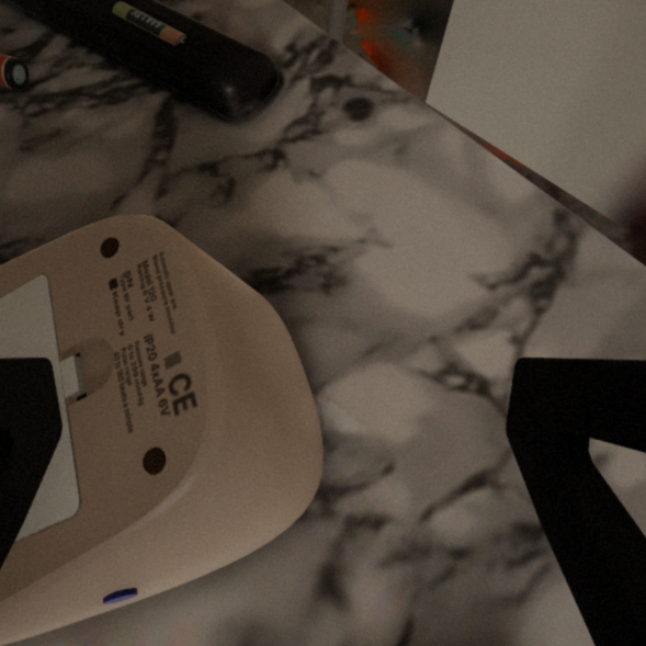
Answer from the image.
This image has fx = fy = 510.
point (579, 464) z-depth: 0.075 m.
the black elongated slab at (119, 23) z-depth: 0.248 m.
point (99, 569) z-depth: 0.116 m.
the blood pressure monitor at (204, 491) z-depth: 0.112 m.
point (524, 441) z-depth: 0.083 m.
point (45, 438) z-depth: 0.081 m.
